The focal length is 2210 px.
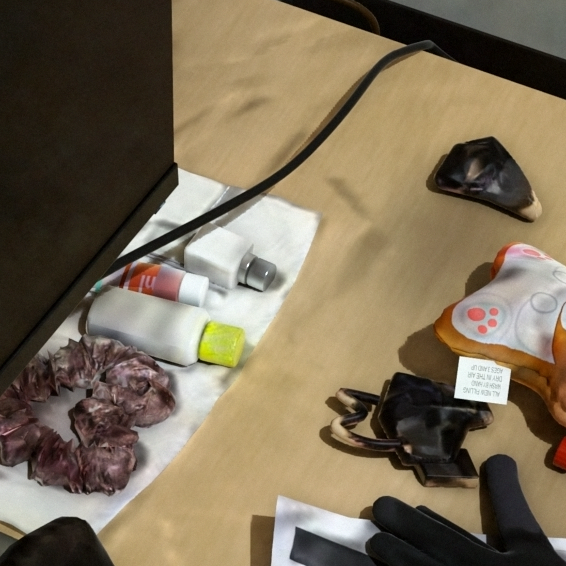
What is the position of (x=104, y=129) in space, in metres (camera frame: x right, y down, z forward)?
(-0.082, -0.070, 1.015)

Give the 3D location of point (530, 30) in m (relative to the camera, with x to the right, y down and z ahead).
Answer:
(0.268, -0.274, 2.397)

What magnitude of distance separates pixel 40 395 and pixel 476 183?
301mm

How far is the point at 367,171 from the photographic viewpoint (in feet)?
4.442

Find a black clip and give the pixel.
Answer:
(428, 420)

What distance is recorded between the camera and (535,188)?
1.349 meters

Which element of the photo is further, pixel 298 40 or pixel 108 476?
pixel 298 40

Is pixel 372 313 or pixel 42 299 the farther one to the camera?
pixel 372 313

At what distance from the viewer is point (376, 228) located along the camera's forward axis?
132.2 cm

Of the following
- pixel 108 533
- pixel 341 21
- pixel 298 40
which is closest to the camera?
pixel 108 533

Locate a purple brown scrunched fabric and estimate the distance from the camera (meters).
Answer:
[119,406], 1.204 meters

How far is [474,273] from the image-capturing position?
130.0 centimetres

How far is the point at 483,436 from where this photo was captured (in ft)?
4.003

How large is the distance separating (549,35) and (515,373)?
4.056ft

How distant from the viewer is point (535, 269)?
48.18 inches

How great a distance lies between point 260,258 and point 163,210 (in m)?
0.079

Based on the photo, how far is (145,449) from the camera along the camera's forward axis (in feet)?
3.940

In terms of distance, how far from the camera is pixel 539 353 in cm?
119.6

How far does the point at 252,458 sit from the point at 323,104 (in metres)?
0.284
